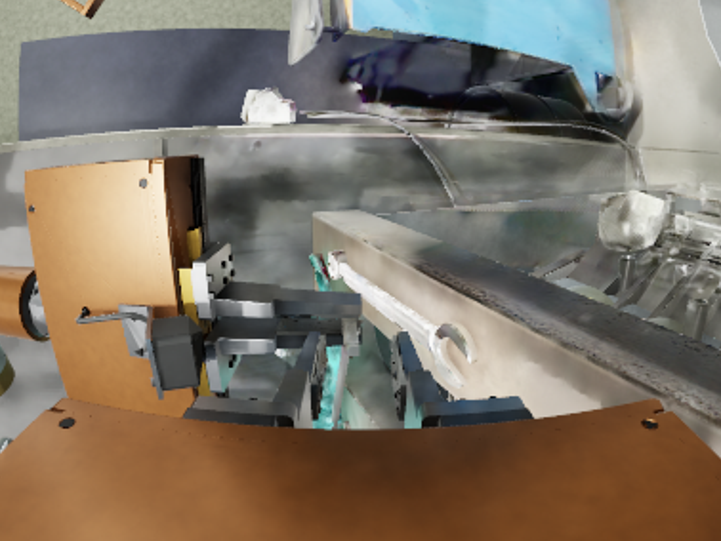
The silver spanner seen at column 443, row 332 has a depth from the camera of 25.6 cm.
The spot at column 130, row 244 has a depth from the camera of 16.7 cm.
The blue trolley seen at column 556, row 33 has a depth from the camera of 82.4 cm.
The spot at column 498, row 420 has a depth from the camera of 9.5 cm.
